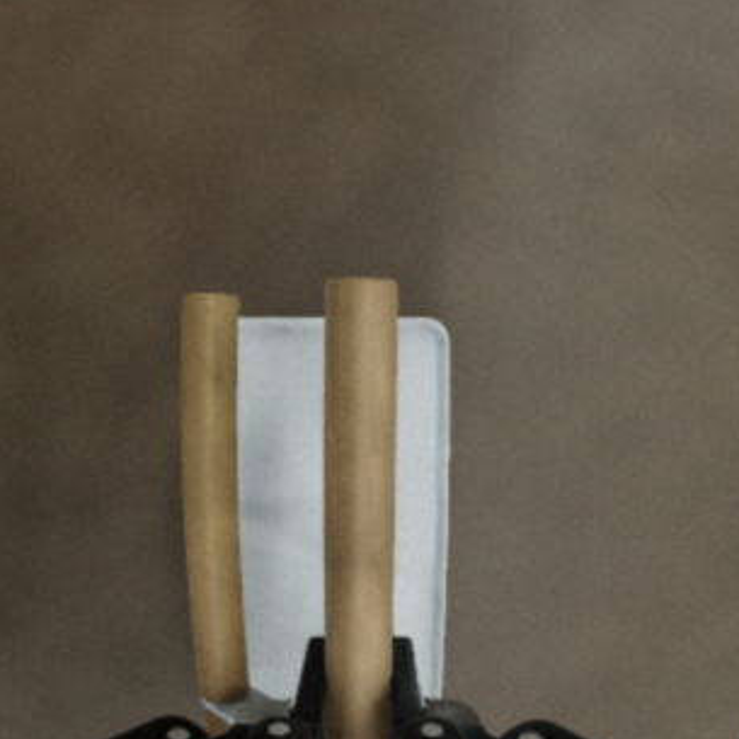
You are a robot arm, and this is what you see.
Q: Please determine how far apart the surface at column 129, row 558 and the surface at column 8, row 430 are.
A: 0.116 meters
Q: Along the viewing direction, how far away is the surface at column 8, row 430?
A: 0.307 meters
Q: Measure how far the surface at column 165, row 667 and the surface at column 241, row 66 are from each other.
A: 0.388 meters
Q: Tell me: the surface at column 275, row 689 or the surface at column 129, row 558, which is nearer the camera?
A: the surface at column 275, row 689
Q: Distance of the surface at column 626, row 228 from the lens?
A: 0.284 meters
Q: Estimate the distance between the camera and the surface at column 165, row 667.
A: 0.315 meters
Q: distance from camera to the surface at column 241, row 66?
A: 0.283 meters
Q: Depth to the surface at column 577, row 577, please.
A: 0.302 meters
